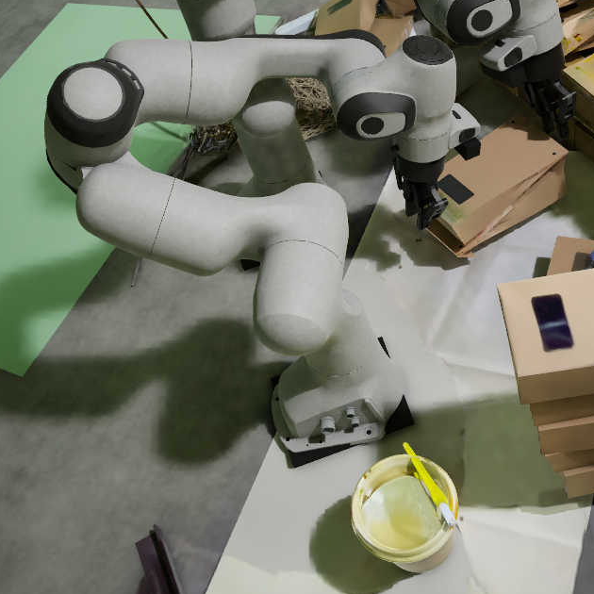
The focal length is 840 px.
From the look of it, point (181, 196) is 1038 millimeters from the camera.
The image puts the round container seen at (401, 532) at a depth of 1102 millimeters.
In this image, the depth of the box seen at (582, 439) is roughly 1022 millimeters.
